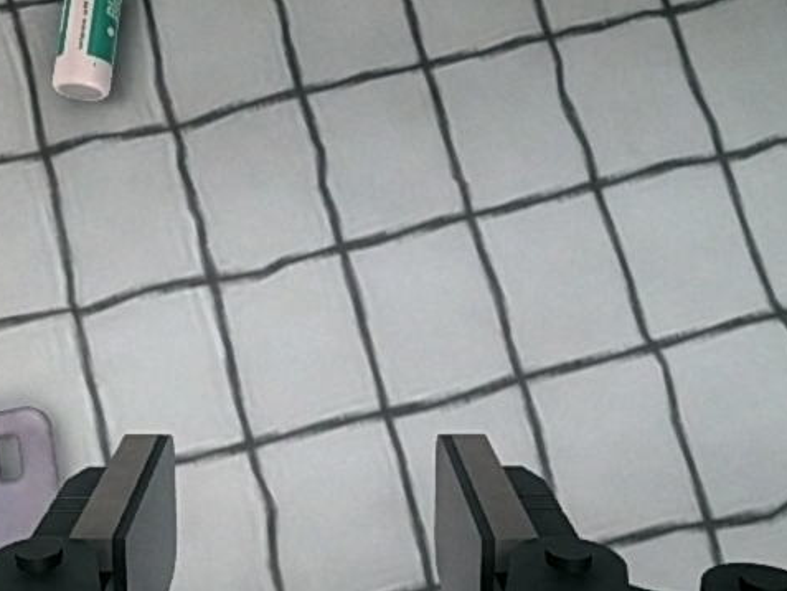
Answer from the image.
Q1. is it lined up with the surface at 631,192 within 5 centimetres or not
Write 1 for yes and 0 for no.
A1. 0

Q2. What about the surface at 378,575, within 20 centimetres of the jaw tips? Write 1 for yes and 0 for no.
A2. 1

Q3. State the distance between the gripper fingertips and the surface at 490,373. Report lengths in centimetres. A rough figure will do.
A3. 14

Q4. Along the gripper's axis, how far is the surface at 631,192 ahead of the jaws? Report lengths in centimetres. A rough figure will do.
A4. 15

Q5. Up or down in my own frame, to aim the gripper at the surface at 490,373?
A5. down

